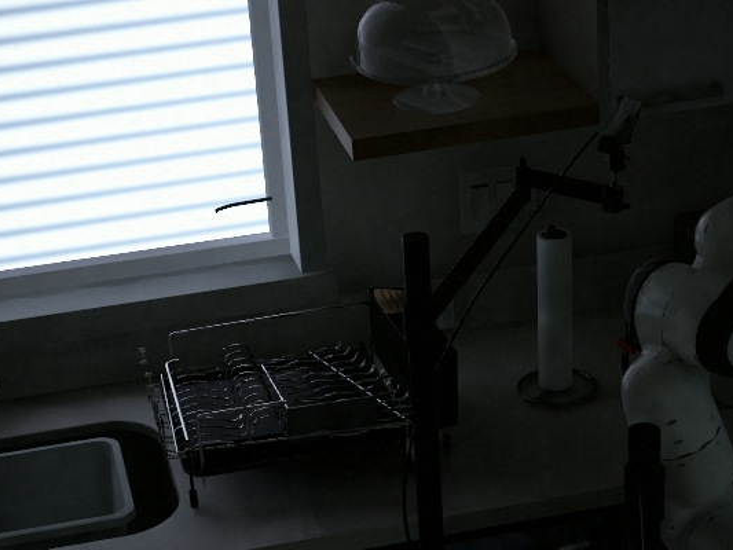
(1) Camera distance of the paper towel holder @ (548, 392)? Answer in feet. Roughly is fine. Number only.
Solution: 12
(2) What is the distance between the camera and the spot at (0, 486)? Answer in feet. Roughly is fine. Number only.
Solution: 11
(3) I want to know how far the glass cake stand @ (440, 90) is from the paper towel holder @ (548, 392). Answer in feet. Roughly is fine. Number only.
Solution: 2
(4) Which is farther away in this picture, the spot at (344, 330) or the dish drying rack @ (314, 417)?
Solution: spot at (344, 330)
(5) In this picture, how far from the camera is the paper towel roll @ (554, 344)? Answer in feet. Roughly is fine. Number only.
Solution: 11
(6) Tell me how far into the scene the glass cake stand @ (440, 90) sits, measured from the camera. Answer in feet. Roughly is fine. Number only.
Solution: 11
